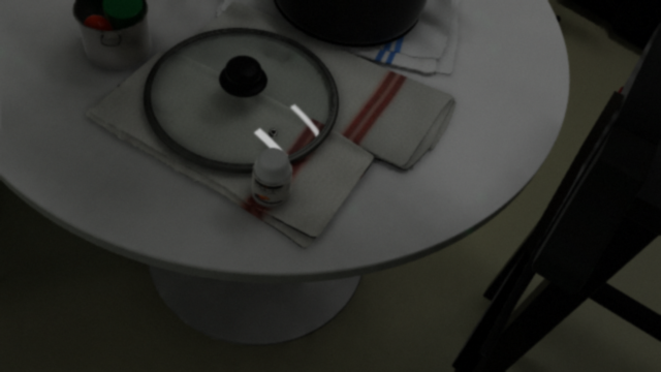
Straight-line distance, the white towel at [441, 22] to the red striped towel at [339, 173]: 13.4 inches.
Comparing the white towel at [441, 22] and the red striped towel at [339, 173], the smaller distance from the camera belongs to the red striped towel.
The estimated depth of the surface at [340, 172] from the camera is 28.8 inches.
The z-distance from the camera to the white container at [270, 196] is 26.4 inches.
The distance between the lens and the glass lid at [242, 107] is 29.0 inches.
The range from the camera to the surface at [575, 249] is 18.7 inches.
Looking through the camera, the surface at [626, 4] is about 80.8 inches away.
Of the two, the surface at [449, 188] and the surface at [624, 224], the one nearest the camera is the surface at [624, 224].
